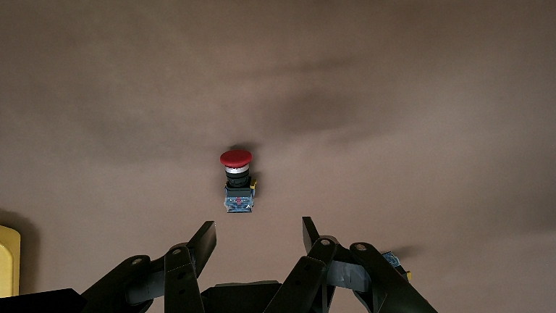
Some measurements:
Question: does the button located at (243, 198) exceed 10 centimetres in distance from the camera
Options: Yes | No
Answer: Yes

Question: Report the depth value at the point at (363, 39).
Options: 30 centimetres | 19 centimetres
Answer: 19 centimetres

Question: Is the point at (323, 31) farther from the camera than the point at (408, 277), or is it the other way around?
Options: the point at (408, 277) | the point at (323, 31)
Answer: the point at (408, 277)

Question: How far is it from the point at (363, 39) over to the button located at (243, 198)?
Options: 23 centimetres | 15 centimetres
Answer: 23 centimetres

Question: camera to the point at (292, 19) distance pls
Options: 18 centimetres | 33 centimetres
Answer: 18 centimetres

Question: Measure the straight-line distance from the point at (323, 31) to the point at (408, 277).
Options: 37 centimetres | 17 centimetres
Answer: 37 centimetres

